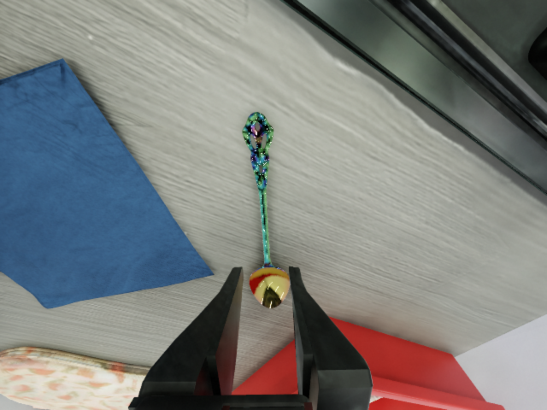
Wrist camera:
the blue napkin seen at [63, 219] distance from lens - 7.2 inches.
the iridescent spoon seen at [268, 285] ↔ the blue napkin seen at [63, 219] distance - 7.8 inches.
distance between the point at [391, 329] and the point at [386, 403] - 9.0 inches.
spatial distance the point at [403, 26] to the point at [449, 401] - 14.8 inches.
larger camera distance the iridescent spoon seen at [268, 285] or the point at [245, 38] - The iridescent spoon seen at [268, 285].
